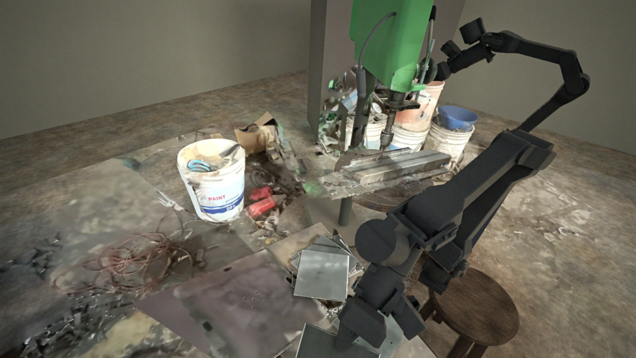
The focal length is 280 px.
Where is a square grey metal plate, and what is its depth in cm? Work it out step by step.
Position in the image: (331, 278)
Edge pixels: (297, 272), (348, 279)
Apparent size = sqrt((348 - 297)^2 + (279 - 272)^2) = 51 px
Physical size ≈ 12.5 cm
Distance from the camera = focal length * physical size / apparent size = 280 * 12.5 / 51 = 68.6 cm
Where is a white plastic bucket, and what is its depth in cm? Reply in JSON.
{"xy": [202, 178], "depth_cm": 135.4}
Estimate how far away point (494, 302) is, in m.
0.88
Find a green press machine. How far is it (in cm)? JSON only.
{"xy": [391, 47], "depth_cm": 75.4}
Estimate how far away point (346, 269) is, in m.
0.69
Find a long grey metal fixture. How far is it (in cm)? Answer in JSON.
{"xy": [359, 170], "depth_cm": 93.7}
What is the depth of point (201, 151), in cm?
160.4
